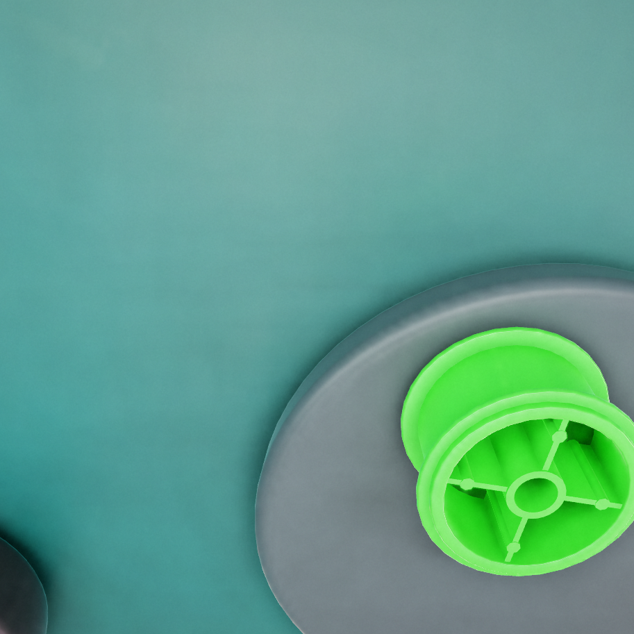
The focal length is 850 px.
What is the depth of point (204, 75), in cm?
12.7
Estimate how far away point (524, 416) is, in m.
0.117
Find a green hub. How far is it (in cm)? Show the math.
Location: (531, 444)
Endpoints: (446, 348), (584, 560)
Apparent size = sqrt((584 - 446)**2 + (560 - 348)**2) = 253 px
True size ~ 3.8 cm
Depth = focal length * true size / apparent size = 850 * 3.8 / 253 = 12.8 cm
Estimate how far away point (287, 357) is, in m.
0.152
